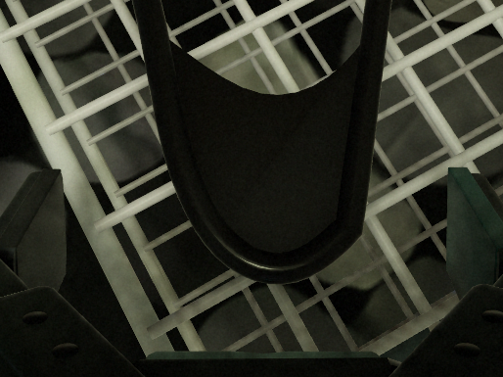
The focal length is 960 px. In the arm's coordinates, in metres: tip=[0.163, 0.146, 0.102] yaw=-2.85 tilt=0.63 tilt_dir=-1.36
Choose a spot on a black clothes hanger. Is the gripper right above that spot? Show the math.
Black clothes hanger: at (233, 169)
Going straight down, the gripper lands at: (250, 224)
Gap right in the image ≈ -0.004 m
Gap up in the image ≈ 0.013 m
Image right, in the arm's axes = (cos(yaw), sin(yaw)) = (cos(-2.85), sin(-2.85)) = (-0.958, -0.287)
Image up, in the arm's axes = (-sin(yaw), cos(yaw)) = (0.287, -0.958)
Move = gap right × image right + gap up × image up = -0.004 × (-0.958, -0.287) + 0.013 × (0.287, -0.958) = (0.008, -0.011) m
New position = tip + move = (0.163, 0.146) + (0.008, -0.011) = (0.171, 0.135) m
Length of the move = √(0.008² + (-0.011)²) = 0.014 m
Lined up (within 0.02 m)? 0.014 < 0.02, so yes
